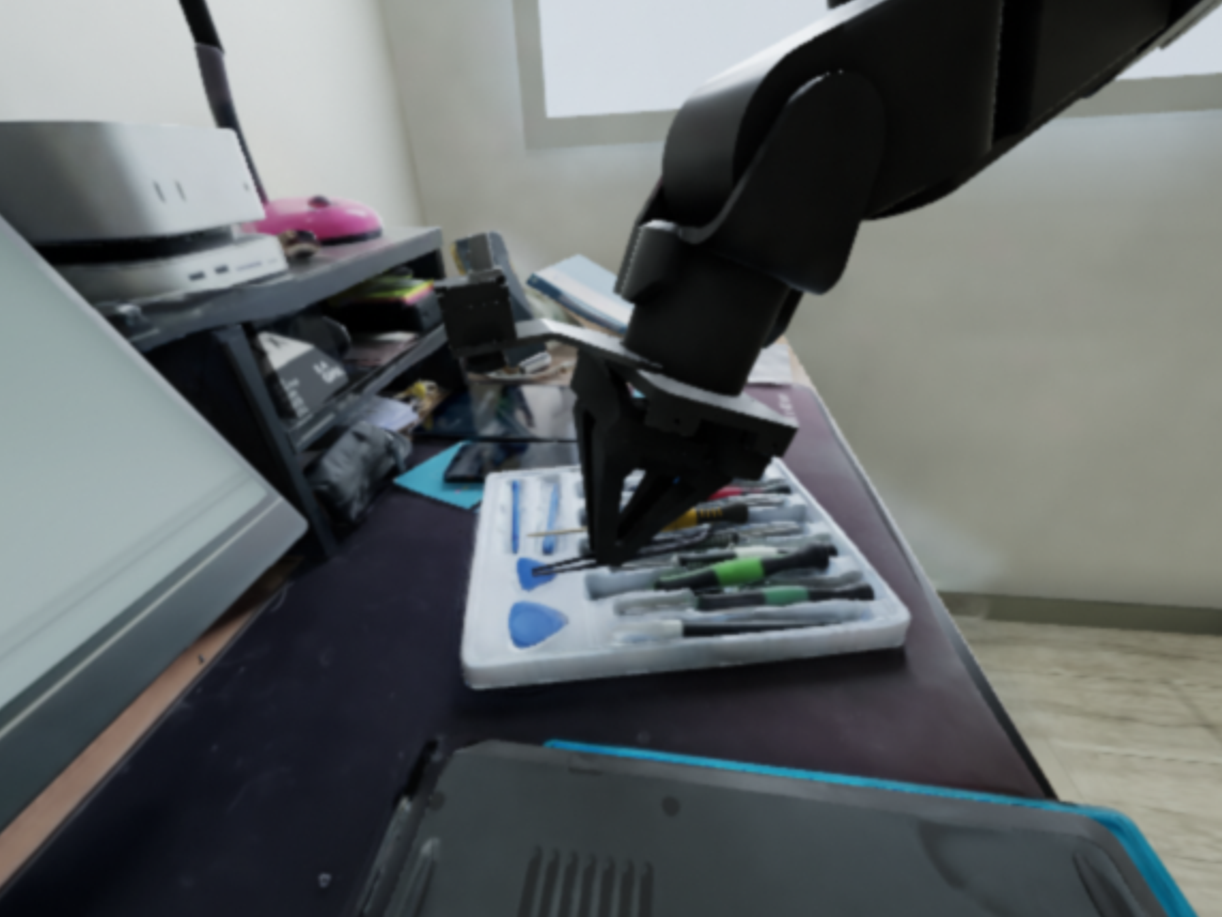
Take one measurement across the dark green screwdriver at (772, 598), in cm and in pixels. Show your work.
True size ≈ 13.8 cm
Edges: (628, 613), (873, 588)
Size in the image = √((873 - 628)² + (613 - 588)²) = 246 px
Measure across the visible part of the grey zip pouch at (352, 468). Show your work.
True size ≈ 5.5 cm
Edges: (333, 444), (377, 499)
Size in the image = √((377 - 333)² + (499 - 444)²) = 70 px
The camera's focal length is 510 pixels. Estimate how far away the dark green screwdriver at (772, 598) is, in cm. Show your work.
Depth = focal length × true size / size in the image = 510 × 13.8 / 246 = 28.6 cm
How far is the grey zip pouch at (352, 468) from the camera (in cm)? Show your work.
Depth = focal length × true size / size in the image = 510 × 5.5 / 70 = 40.1 cm
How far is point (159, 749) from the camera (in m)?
0.24
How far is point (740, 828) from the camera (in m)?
0.17
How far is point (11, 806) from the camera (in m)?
0.13
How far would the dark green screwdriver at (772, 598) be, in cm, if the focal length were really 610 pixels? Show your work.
Depth = focal length × true size / size in the image = 610 × 13.8 / 246 = 34.2 cm
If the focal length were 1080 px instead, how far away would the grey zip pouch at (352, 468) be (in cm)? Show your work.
Depth = focal length × true size / size in the image = 1080 × 5.5 / 70 = 84.9 cm
